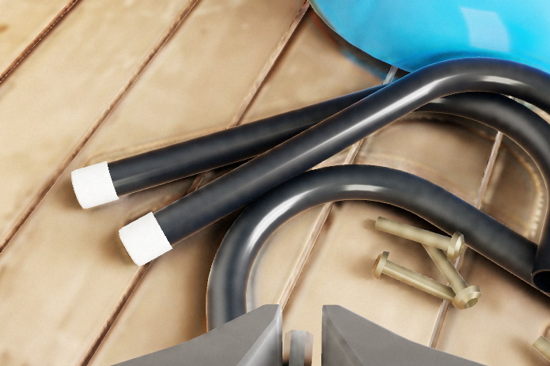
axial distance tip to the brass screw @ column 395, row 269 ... 11.3 cm
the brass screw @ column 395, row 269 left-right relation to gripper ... right
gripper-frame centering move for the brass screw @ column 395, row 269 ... right 3.1 cm / down 3.9 cm
